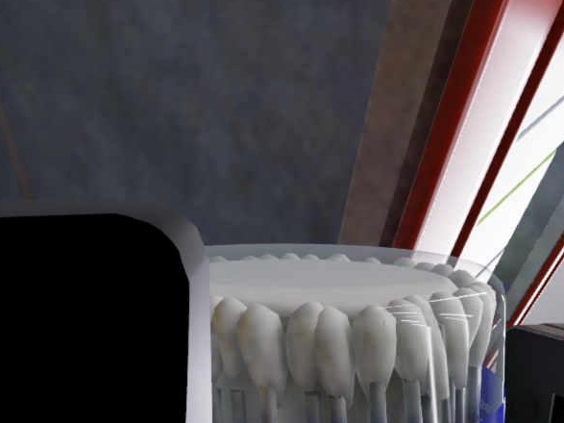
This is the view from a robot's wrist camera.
Q: How much distance separates the camera from the surface at <221, 185> (m)?
A: 0.317 m
Q: Compute the norm of the vector from the surface at <70, 91> to the surface at <543, 342>. Measure in m.
A: 0.297 m
Q: what depth is the surface at <67, 28> at
Measure in m.
A: 0.346 m
Q: Find the distance between the surface at <208, 146> and the surface at <234, 21>. Measure in m.
A: 0.073 m
